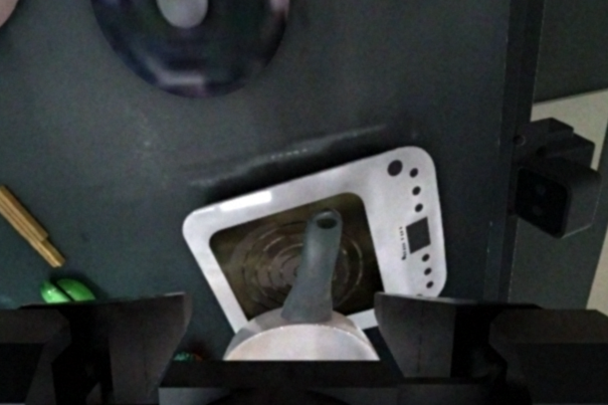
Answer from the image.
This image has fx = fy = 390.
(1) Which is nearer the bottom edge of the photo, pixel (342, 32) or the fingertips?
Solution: The fingertips
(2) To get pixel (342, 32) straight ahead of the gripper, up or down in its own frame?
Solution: Up
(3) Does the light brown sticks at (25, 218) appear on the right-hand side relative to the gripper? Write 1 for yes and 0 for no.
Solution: 0
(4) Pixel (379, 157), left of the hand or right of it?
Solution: Right
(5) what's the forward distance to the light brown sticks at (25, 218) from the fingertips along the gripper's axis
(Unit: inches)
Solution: 4.2 inches
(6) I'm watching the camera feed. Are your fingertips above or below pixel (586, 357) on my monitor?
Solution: Above
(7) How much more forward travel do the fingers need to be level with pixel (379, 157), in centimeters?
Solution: 7.8 centimeters
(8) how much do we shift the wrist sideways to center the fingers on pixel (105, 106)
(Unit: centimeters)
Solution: 11.6 centimeters left
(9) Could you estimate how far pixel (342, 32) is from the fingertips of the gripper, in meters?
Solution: 0.167 meters
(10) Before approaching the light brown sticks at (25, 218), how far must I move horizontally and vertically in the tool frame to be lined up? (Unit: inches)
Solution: 7.5 inches left, 0.7 inches up
